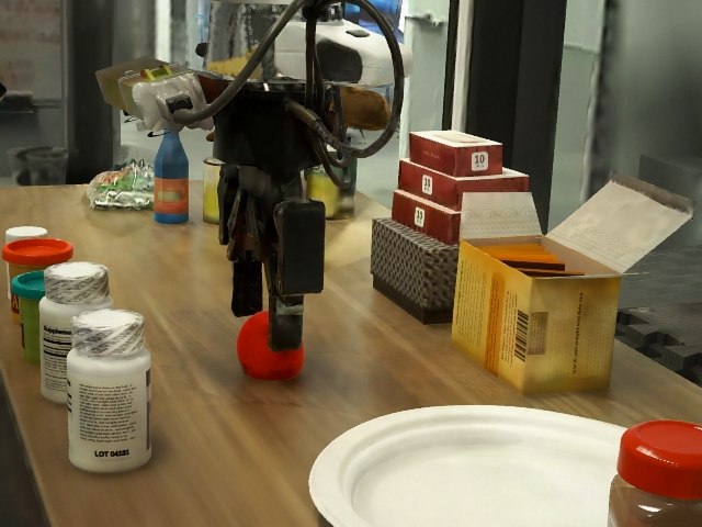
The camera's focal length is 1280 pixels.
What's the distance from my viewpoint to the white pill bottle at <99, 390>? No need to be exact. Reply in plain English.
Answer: The camera sees the white pill bottle at <99, 390> at a depth of 27 inches.
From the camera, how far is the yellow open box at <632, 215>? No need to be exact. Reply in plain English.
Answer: Seen from the camera, the yellow open box at <632, 215> lies at a depth of 36 inches.
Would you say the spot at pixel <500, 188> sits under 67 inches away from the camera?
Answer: yep
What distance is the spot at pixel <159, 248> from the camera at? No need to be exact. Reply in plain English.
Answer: The camera is separated from the spot at pixel <159, 248> by 47 inches.
